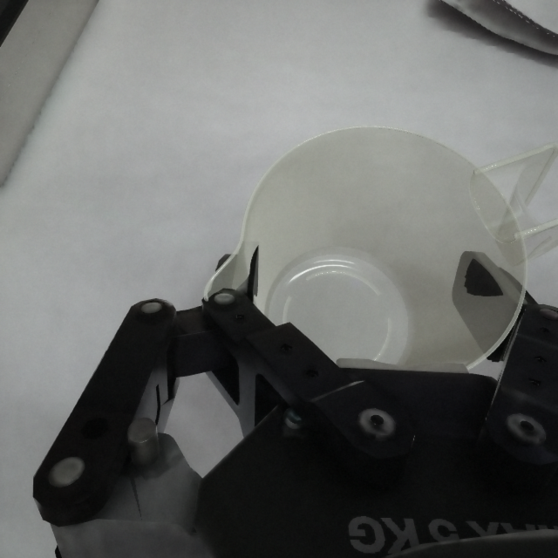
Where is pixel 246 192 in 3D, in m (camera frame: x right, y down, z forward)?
(-0.020, -0.053, 0.267)

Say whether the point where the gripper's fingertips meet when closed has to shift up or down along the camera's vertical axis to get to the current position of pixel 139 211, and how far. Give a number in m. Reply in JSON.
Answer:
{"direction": "up", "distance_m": 0.033}

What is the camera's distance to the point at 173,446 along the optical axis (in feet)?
0.276

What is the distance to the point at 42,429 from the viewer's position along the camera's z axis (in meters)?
0.218

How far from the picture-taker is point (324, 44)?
0.309 m

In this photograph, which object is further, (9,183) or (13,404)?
(9,183)

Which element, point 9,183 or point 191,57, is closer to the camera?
point 9,183

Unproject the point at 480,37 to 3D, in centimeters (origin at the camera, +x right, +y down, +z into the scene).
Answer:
(14.3, -17.1, 31.1)

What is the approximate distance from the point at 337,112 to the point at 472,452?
251mm

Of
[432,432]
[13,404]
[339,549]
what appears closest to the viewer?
[339,549]

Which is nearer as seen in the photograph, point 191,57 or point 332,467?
point 332,467

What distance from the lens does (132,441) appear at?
77 millimetres

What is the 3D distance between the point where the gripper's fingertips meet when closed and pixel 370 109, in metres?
0.160

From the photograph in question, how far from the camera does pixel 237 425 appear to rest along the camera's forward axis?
8.62 inches

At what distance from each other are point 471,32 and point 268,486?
1.143ft

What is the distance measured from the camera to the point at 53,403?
0.223 m

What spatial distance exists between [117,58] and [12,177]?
11.0cm

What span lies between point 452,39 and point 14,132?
0.978 feet

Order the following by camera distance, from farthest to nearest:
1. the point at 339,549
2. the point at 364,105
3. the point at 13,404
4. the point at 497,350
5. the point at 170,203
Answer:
1. the point at 364,105
2. the point at 170,203
3. the point at 13,404
4. the point at 497,350
5. the point at 339,549

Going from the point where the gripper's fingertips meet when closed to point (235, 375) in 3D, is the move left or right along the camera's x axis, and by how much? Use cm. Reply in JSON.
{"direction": "left", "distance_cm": 4.1}

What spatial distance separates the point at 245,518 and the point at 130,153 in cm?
25.5

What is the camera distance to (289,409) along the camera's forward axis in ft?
0.287

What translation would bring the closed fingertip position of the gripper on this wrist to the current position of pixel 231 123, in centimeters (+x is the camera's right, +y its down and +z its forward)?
(-6.0, -9.4, 11.3)

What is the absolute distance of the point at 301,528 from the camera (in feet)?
0.217

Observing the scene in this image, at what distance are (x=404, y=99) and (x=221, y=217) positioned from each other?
14.7 centimetres

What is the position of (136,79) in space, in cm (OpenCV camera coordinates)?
(-9.7, -13.5, 29.8)

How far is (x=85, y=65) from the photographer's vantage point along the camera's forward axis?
30.2 cm
